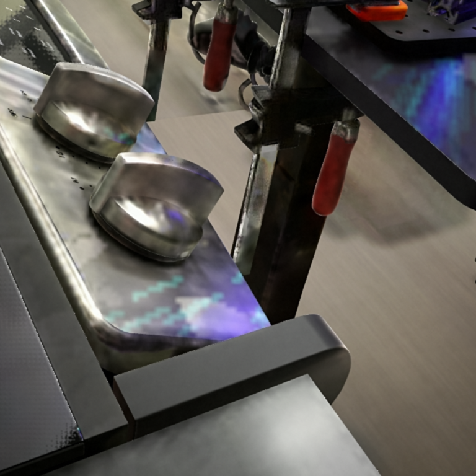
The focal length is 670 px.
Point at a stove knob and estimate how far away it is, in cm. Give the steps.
Pixel: (108, 105)
Endpoints: (47, 82), (139, 131)
Size in pixels = sqrt((139 - 47)**2 + (131 - 82)**2) = 104 px
Actual size ~ 5.3 cm
Depth = focal length * actual size / size in pixels = 670 * 5.3 / 104 = 34.1 cm
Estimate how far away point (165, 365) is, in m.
0.226
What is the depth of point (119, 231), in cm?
27.8
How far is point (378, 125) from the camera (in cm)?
41.7
